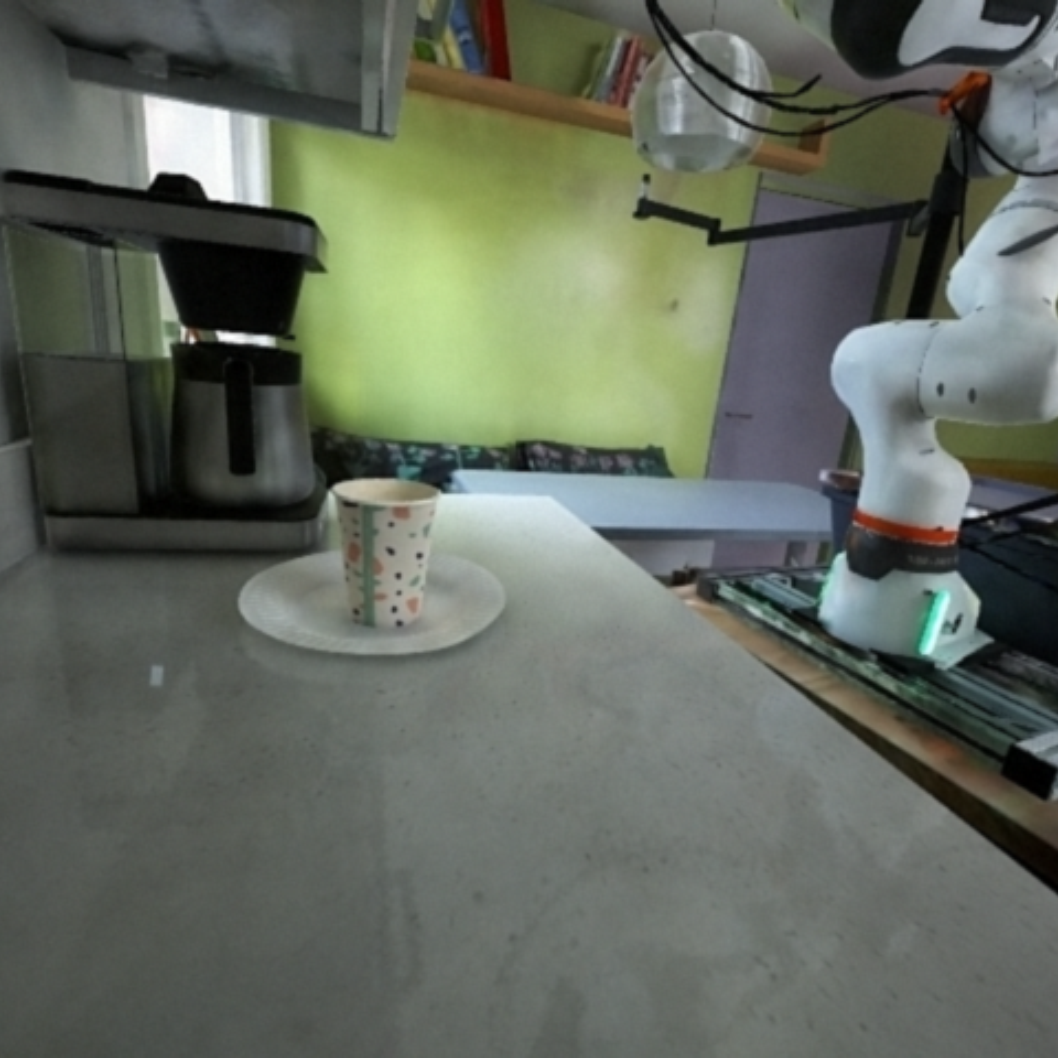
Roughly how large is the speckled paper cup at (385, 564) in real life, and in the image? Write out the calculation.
True size ≈ 13.2 cm
Opposite edges: (385, 478), (385, 628)
Apparent size = 628 - 478 = 150 px
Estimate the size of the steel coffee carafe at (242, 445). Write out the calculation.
True size ≈ 17.6 cm
Opposite edges: (242, 343), (242, 509)
Apparent size = 509 - 343 = 166 px
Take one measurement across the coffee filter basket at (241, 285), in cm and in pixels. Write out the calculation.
True size ≈ 8.3 cm
Opposite edges: (221, 332), (231, 247)
Apparent size = sqrt((231 - 221)^2 + (332 - 247)^2) = 86 px
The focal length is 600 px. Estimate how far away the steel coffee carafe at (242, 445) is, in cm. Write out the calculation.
Depth = focal length * true size / apparent size = 600 * 17.6 / 166 = 63.6 cm
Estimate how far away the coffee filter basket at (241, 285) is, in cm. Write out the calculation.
Depth = focal length * true size / apparent size = 600 * 8.3 / 86 = 57.9 cm
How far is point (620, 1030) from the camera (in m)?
0.213
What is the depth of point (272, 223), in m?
0.563
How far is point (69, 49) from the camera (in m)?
0.695
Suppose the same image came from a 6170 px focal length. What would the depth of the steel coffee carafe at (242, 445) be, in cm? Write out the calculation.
Depth = focal length * true size / apparent size = 6170 * 17.6 / 166 = 654.2 cm
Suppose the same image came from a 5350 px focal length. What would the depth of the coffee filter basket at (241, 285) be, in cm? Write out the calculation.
Depth = focal length * true size / apparent size = 5350 * 8.3 / 86 = 516.3 cm
